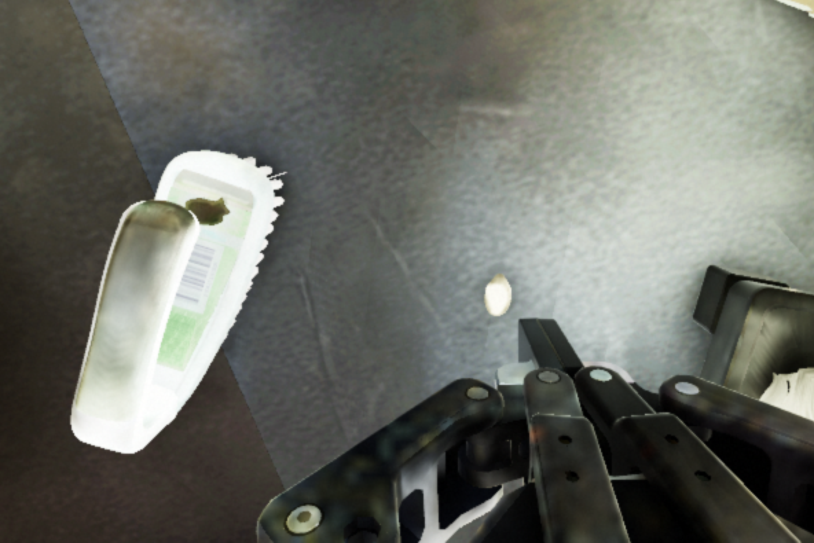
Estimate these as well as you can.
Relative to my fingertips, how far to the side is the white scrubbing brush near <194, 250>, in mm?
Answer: 121 left
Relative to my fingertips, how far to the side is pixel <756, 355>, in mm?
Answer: 84 right
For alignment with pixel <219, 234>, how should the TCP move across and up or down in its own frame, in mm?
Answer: 112 left, then 34 up
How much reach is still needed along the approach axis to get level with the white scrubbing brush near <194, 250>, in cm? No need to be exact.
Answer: 2
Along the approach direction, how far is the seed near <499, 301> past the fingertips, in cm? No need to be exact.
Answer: 4
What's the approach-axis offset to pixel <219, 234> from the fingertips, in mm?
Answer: 19
